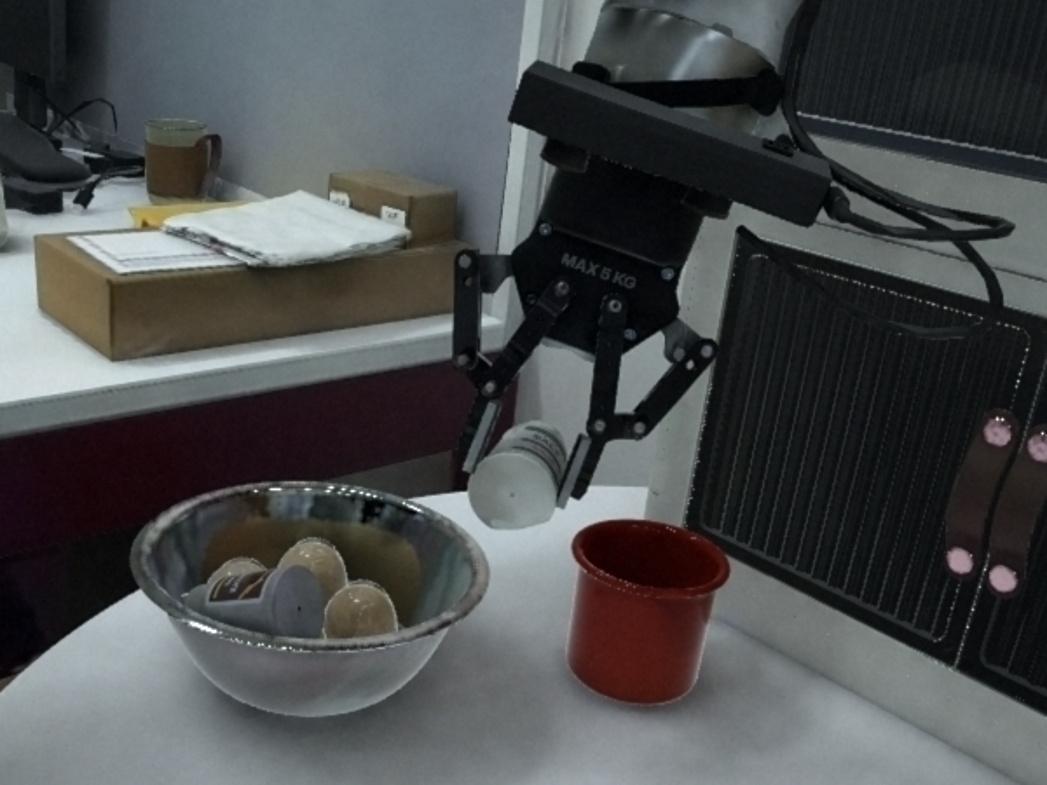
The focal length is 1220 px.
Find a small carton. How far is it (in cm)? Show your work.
Pixel: (355, 187)
Edge pixels: (328, 191), (455, 226)
Size in the image = √((455 − 328)² + (226 − 191)²) = 132 px
Physical size ≈ 15.0 cm
Distance = focal length × physical size ÷ size in the image = 1220 × 15.0 ÷ 132 = 138.6 cm
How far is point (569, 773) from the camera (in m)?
0.647
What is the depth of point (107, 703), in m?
0.670
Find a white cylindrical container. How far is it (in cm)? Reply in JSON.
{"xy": [519, 494], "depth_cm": 59.9}
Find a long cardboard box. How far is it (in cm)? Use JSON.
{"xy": [206, 292], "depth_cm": 118.6}
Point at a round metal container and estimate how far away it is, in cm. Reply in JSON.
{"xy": [355, 520], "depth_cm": 76.9}
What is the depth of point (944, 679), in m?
0.692
